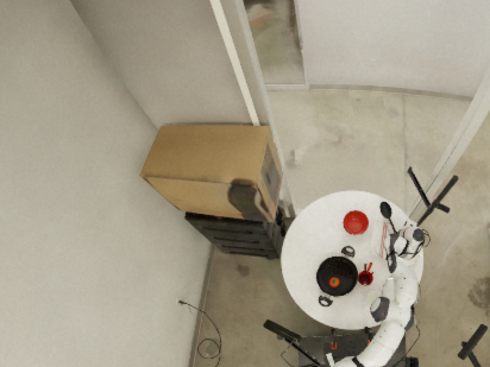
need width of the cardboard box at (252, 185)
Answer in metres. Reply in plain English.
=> From the image, the width of the cardboard box at (252, 185) is estimated at 0.78 m.
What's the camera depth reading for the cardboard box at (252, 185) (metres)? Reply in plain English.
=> In this image, the depth of the cardboard box at (252, 185) is roughly 1.20 m.
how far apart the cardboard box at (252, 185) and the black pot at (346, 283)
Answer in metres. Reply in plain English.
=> A straight line from the cardboard box at (252, 185) to the black pot at (346, 283) would be 0.87 m long.
